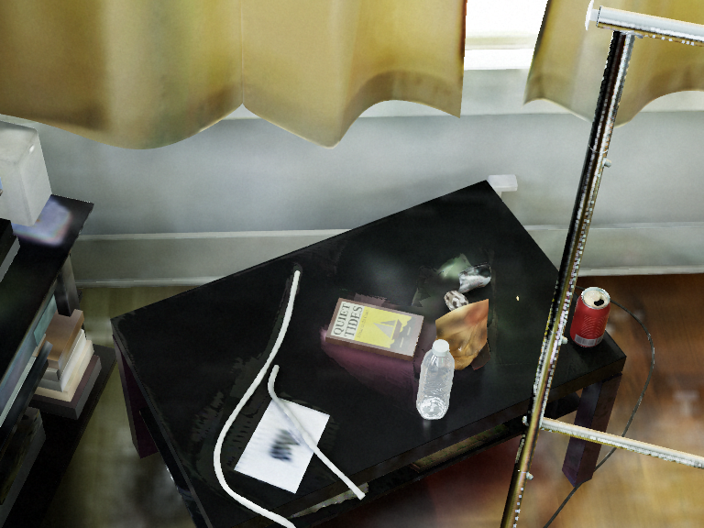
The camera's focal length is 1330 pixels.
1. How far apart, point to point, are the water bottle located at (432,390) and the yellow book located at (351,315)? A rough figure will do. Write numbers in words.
twenty-nine centimetres
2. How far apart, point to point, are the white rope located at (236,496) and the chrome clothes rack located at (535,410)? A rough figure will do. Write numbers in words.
sixty-six centimetres
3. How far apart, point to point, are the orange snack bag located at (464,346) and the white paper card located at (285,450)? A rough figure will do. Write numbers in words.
forty-one centimetres
